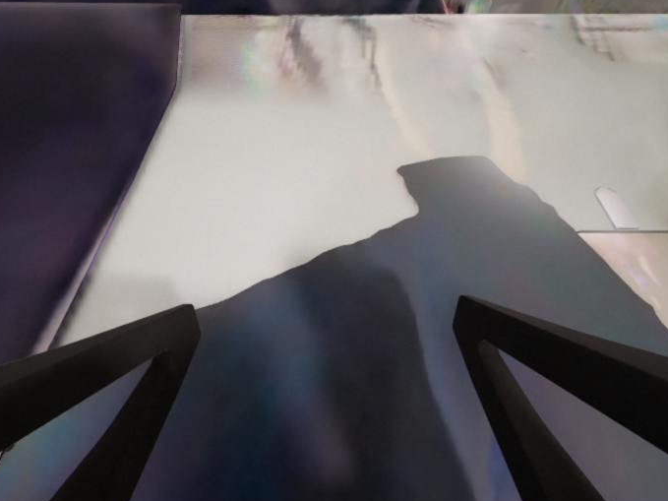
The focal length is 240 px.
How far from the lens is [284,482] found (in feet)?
0.288

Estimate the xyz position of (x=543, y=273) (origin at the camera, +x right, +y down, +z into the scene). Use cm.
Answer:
(10.5, 1.1, 12.4)

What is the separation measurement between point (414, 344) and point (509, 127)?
0.574 feet

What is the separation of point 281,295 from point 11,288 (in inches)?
4.99

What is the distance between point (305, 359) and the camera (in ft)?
0.342

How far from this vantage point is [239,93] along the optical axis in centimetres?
19.0

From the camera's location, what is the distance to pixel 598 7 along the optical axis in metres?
0.284

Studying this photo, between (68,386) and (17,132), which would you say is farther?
(17,132)

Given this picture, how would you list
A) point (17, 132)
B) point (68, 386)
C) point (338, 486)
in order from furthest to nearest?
point (17, 132) > point (338, 486) > point (68, 386)

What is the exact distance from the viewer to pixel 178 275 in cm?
12.6

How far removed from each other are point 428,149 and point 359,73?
3.89 inches

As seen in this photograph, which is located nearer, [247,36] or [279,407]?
[279,407]

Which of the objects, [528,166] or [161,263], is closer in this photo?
[161,263]

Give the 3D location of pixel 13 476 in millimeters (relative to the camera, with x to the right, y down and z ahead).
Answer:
(-115, 81, 88)

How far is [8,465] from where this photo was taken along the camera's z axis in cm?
9.0

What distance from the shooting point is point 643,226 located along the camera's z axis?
14.1 cm

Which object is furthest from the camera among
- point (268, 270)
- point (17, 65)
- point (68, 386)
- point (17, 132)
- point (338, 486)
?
point (17, 65)

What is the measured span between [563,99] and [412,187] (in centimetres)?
16.0

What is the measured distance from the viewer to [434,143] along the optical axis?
169 mm

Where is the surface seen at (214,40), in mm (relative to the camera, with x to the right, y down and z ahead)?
(-112, -197, 223)

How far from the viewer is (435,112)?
183 millimetres

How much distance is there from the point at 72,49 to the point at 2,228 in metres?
0.180

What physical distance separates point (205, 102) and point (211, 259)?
135 millimetres
